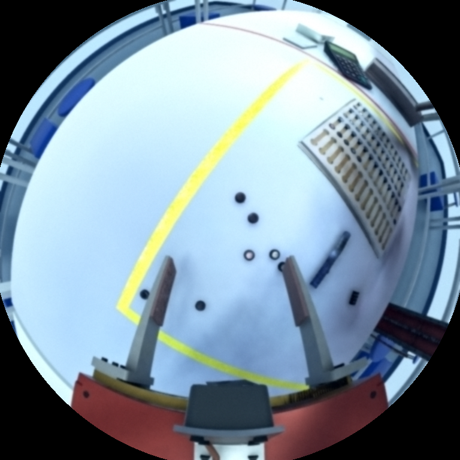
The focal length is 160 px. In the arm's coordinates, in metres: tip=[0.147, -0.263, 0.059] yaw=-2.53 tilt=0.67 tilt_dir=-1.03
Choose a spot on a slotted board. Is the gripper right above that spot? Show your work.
Slotted board: at (368, 185)
Spot straight below the gripper: (227, 260)
Error right in the picture ≈ 0.205 m
Error up in the picture ≈ 0.098 m
Picture right, in the arm's axes = (cos(yaw), sin(yaw)) = (cos(-2.53), sin(-2.53)) = (-0.819, -0.574)
Picture up, in the arm's axes = (-sin(yaw), cos(yaw)) = (0.574, -0.819)
Move = error right × picture right + error up × picture up = 0.205 × (-0.819, -0.574) + 0.098 × (0.574, -0.819) = (-0.112, -0.198) m
Goal = tip + move = (0.147, -0.263) + (-0.112, -0.198) = (0.035, -0.461) m
Distance to move = √((-0.112)² + (-0.198)²) = 0.227 m
Lined up (within 0.02 m)? 0.227 ≥ 0.02, so no
